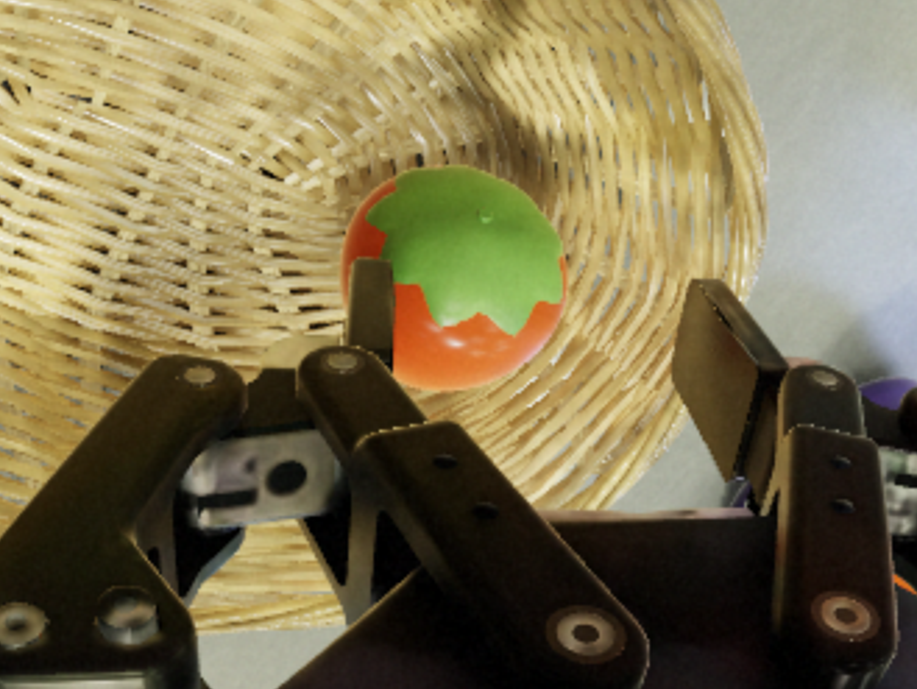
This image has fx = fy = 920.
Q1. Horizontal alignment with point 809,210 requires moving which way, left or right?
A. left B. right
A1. B

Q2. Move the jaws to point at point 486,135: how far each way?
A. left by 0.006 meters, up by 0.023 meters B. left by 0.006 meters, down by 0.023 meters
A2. A

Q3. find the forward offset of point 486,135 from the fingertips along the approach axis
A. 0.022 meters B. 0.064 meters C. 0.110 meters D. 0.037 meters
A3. D

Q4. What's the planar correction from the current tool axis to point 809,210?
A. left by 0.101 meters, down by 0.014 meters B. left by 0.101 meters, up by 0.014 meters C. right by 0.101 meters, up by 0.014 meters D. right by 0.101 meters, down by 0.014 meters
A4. D

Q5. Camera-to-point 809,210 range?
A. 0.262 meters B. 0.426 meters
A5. A

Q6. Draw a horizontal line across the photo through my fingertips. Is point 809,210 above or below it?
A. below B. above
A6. B

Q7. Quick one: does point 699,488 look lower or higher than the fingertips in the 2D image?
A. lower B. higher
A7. A

